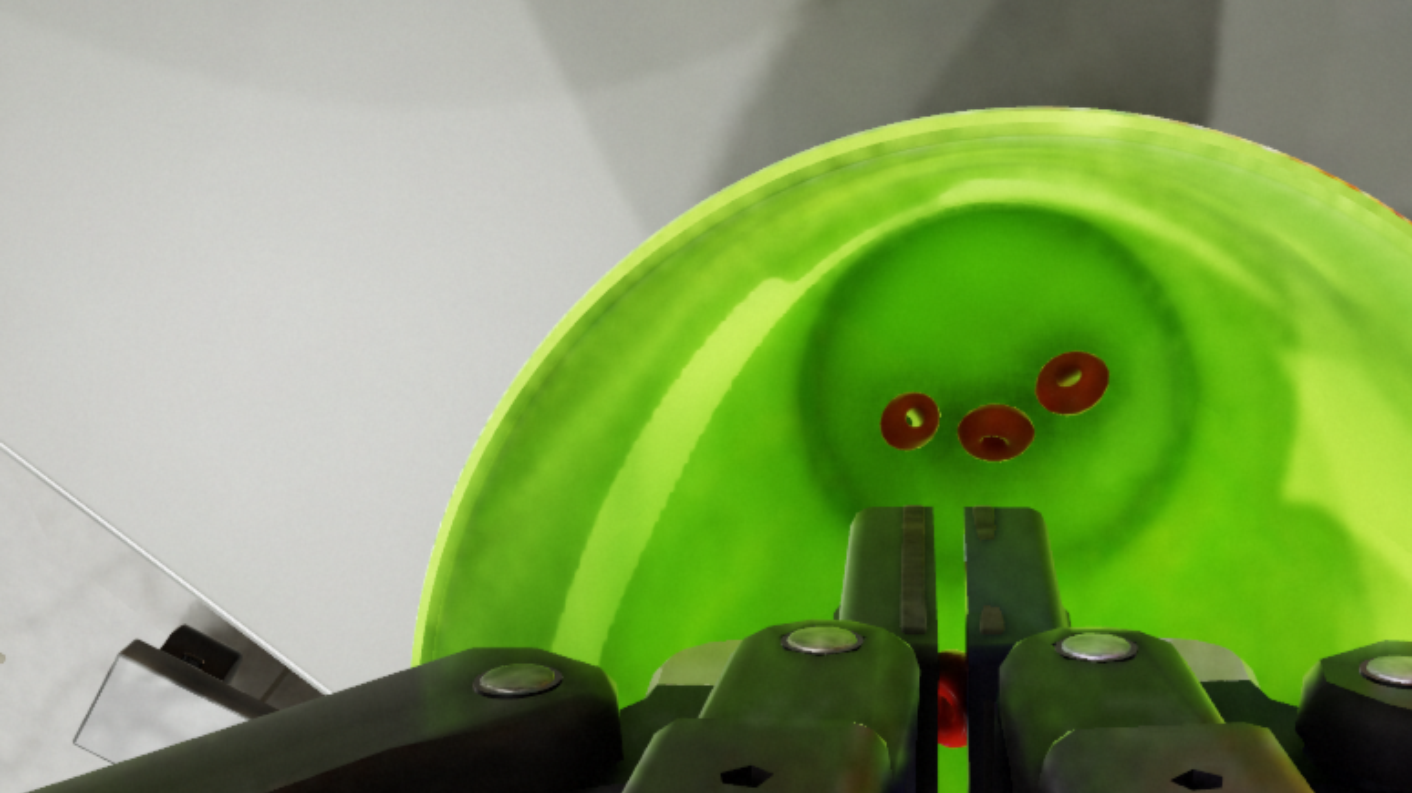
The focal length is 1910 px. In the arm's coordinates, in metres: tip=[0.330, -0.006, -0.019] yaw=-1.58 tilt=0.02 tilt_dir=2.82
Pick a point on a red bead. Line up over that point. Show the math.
Red bead: pixel (1009, 442)
Where the gripper would land: (951, 424)
Gap right in the image ≈ 0.007 m
Gap up in the image ≈ 0.000 m
Image right, in the arm's axes = (cos(yaw), sin(yaw)) = (cos(-1.58), sin(-1.58)) = (-0.009, -1.000)
Image up, in the arm's axes = (-sin(yaw), cos(yaw)) = (1.000, -0.009)
Move = gap right · image right + gap up · image up = 0.007 · (-0.009, -1.000) + 0.000 · (1.000, -0.009) = (0.000, -0.007) m
Target = tip + move = (0.330, -0.006) + (0.000, -0.007) = (0.330, -0.013) m
Distance to move = √(0.000² + (-0.007)²) = 0.007 m
Lined up before moving (within 0.02 m)? 0.007 < 0.02, so yes
